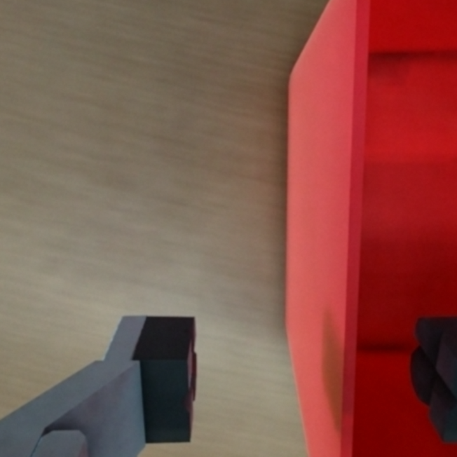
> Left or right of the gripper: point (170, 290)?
left
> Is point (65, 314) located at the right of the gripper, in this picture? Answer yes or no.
no
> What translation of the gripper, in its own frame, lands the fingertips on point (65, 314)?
left 8.7cm / down 4.7cm / forward 9.1cm
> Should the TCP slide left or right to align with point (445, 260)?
right
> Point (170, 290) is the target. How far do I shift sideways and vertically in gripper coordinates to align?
left 4.2cm / down 3.6cm
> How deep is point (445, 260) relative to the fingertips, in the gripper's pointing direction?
approx. 9.2cm
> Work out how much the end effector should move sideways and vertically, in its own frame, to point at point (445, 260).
right 7.4cm / down 2.2cm
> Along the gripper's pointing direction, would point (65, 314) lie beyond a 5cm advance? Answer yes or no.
yes
